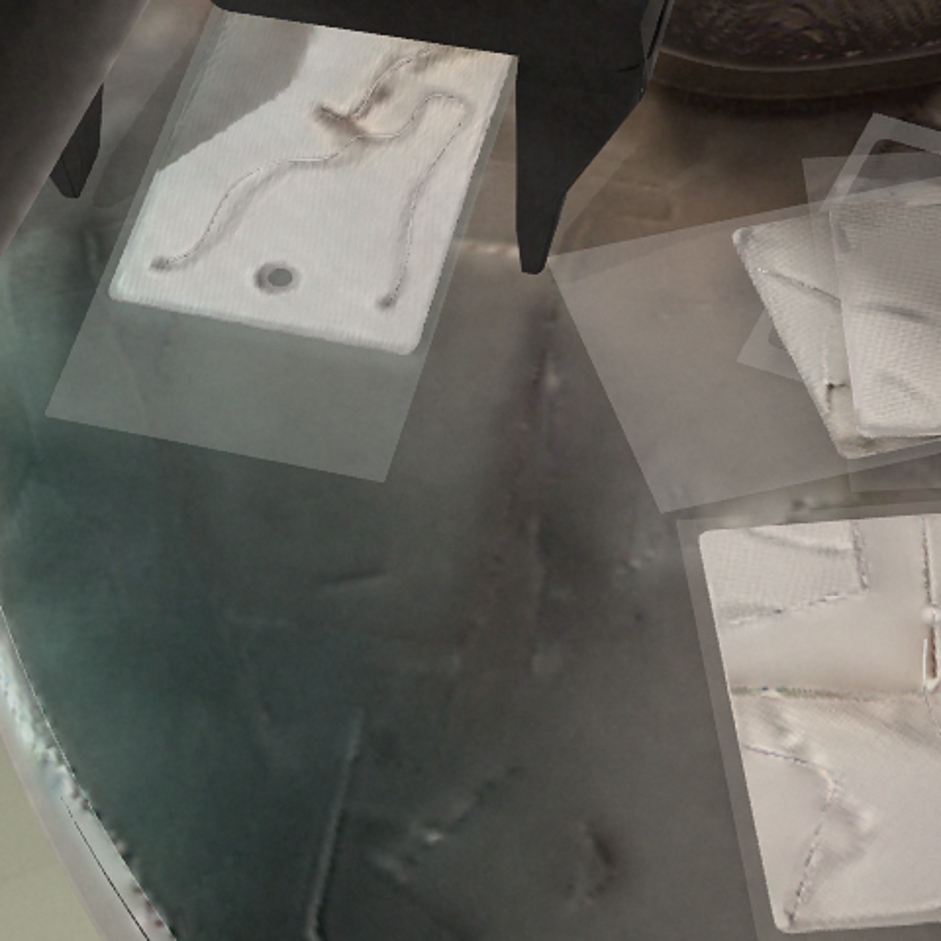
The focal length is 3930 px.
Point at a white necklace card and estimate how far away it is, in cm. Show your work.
Location: (234, 273)
Edges: (137, 189), (448, 290)
Span in pixels = sqrt((448 - 137)^2 + (290 - 189)^2) = 327 px
True span ≈ 6.1 cm
Depth = focal length * true span / span in pixels = 3930 * 6.1 / 327 = 73.3 cm
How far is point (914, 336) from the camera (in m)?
0.67
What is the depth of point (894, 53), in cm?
72.2
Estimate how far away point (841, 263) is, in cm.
68.2
